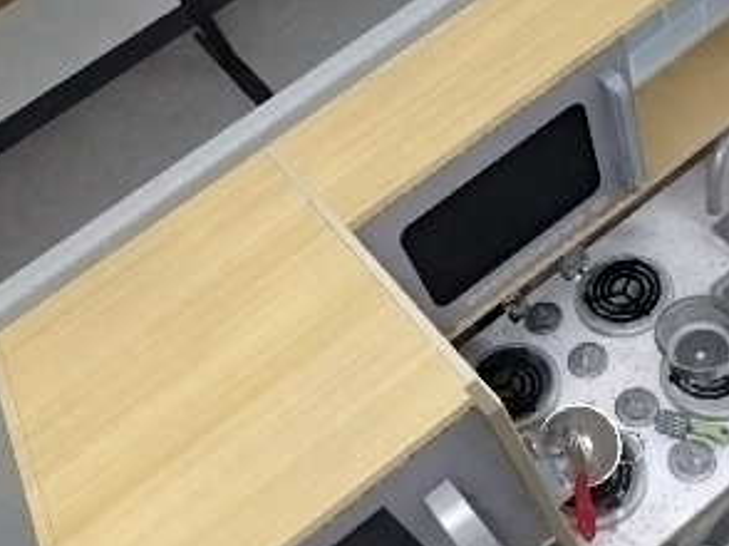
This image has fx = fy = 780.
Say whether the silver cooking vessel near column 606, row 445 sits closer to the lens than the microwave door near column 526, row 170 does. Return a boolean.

False

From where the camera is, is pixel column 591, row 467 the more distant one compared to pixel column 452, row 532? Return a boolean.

True

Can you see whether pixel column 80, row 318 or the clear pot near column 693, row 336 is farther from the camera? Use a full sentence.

Between pixel column 80, row 318 and the clear pot near column 693, row 336, the object deeper in the scene is the clear pot near column 693, row 336.

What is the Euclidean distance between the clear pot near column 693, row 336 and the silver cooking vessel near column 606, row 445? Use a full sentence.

As the crow flies, the clear pot near column 693, row 336 to the silver cooking vessel near column 606, row 445 is 7.2 inches.

